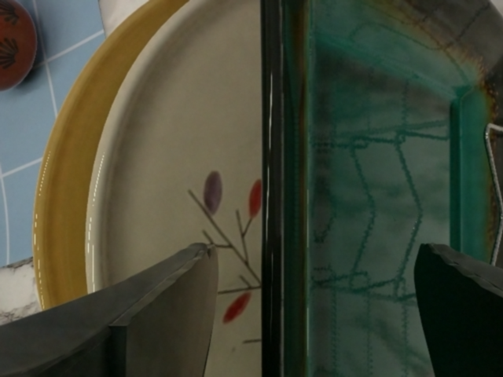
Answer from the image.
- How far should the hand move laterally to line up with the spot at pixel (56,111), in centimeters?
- left 22.1 centimeters
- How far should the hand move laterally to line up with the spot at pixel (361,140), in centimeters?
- right 1.6 centimeters
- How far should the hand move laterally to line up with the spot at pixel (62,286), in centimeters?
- left 7.8 centimeters
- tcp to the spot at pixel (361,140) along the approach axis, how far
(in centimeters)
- approximately 5.0 centimeters
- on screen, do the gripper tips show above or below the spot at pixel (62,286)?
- above
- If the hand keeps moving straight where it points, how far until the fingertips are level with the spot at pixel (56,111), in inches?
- approximately 11.1 inches
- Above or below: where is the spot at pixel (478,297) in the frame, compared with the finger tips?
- below
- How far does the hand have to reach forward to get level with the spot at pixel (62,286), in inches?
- approximately 0.6 inches
